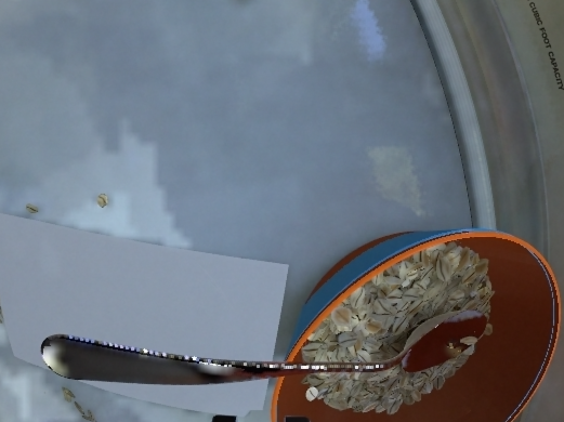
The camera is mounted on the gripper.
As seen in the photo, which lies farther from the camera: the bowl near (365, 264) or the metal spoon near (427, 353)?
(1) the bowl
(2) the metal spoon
2
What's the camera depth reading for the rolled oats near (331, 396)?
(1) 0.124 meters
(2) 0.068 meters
1
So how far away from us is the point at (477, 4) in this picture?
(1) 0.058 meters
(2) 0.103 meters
2
